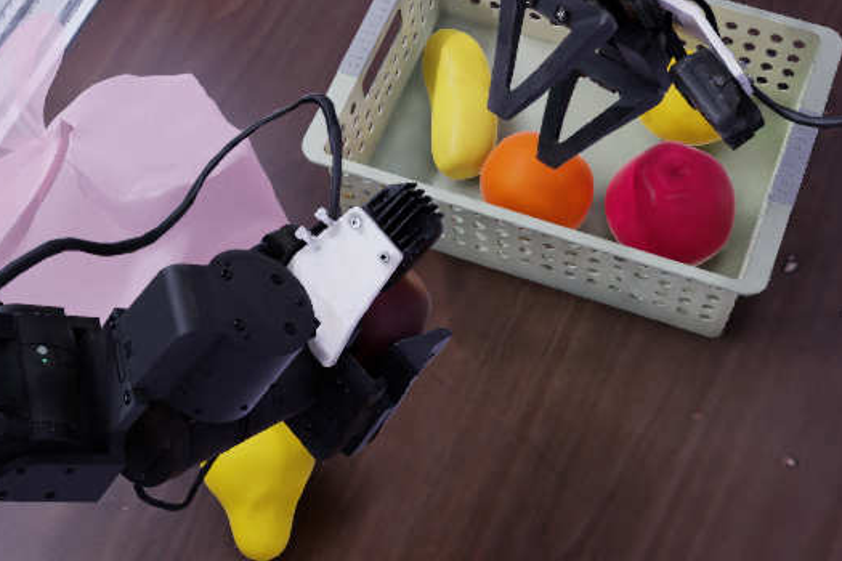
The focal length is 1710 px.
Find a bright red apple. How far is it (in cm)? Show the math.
Location: (676, 204)
Endpoints: (610, 181), (734, 219)
Span in the image = √((734 - 610)² + (219 - 181)²) = 130 px
Physical span ≈ 8.1 cm
Depth = focal length · physical span / span in the image = 1710 · 8.1 / 130 = 106.5 cm
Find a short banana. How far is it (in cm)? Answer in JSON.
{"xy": [469, 72], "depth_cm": 114.9}
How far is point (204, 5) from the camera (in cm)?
123.9
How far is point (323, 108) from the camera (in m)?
0.837
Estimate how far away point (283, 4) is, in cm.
123.7
